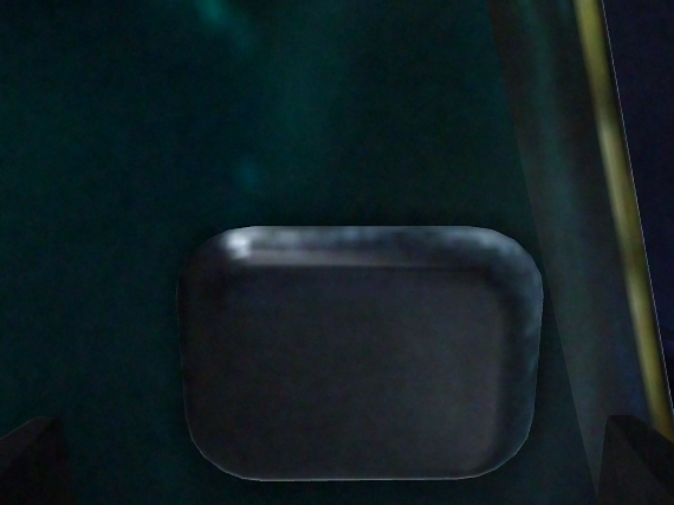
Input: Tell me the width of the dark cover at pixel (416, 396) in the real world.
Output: 45 millimeters.
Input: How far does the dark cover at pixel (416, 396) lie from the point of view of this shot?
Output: 138 millimeters.
